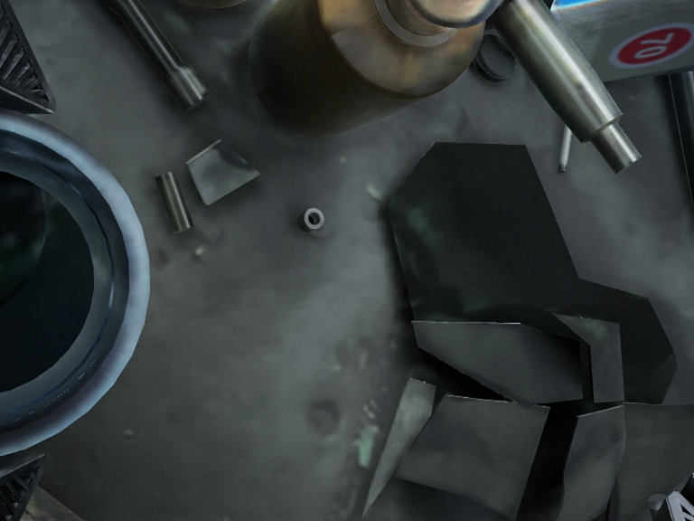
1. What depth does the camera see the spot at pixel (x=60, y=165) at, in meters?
~0.171 meters
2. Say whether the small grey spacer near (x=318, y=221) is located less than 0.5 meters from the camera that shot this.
Yes
